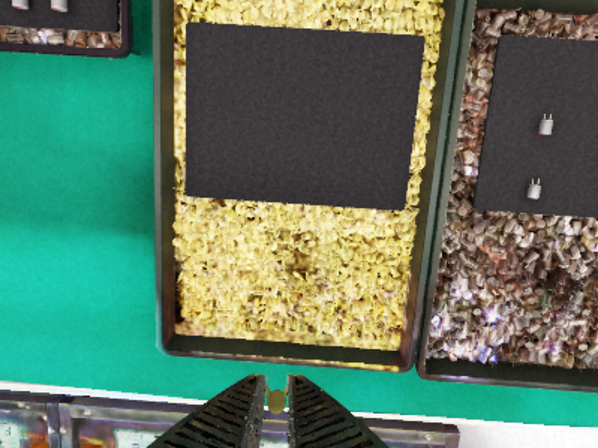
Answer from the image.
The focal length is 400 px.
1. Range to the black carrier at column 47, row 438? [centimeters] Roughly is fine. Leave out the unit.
34
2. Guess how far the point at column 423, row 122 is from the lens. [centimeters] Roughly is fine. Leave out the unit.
25
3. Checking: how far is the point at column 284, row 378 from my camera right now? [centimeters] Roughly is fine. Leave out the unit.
31
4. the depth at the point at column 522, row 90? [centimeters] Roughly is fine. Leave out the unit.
24
